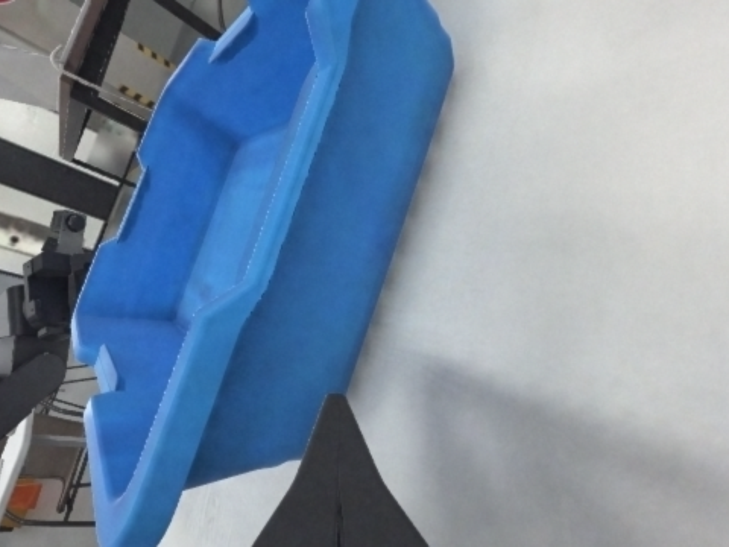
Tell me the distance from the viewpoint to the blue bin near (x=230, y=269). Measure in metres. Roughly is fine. 0.30 m, roughly.
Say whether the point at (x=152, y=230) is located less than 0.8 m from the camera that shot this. yes
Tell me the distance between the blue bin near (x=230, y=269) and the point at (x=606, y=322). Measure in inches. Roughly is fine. roughly 10 in
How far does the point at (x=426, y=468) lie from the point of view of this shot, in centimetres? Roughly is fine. Around 13 cm.
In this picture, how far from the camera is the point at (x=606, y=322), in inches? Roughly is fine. Looks like 4 in.
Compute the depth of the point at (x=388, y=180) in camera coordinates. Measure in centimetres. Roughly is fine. Its depth is about 15 cm.
